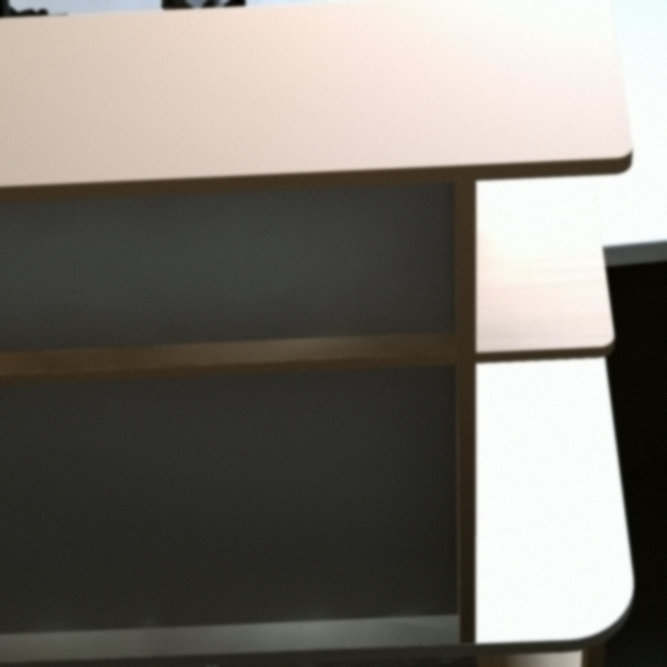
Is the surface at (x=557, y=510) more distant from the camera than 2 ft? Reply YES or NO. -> YES
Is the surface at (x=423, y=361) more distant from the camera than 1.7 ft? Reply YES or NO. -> YES
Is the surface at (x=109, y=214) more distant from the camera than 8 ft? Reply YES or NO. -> NO
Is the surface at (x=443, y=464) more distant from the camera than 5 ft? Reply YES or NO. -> NO
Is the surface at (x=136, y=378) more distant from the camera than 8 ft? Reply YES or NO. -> NO
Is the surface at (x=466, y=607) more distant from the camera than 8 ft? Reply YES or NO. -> NO
